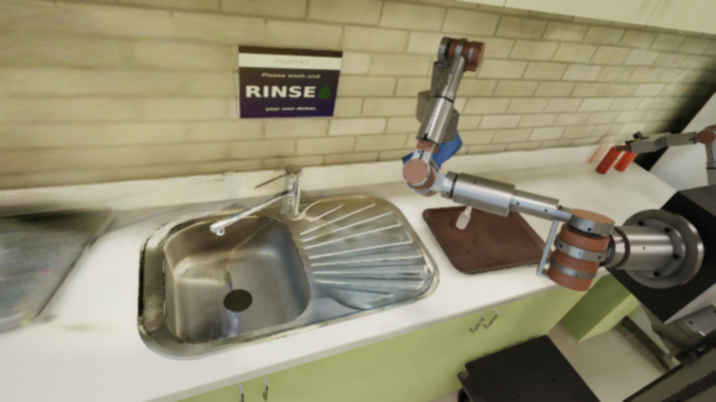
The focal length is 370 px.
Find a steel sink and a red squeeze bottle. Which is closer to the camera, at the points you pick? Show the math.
Steel sink: pixel (350, 257), depth ≈ 112.6 cm
Red squeeze bottle: pixel (608, 162), depth ≈ 181.2 cm
Compare the depths: 112.6 < 181.2
Closer to the camera: steel sink
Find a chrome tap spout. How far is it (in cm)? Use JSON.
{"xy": [243, 213], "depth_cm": 101.0}
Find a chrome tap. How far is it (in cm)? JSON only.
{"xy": [295, 194], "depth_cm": 114.8}
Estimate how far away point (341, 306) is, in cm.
98.7
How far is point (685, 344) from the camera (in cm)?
92.3
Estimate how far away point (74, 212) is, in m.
1.008
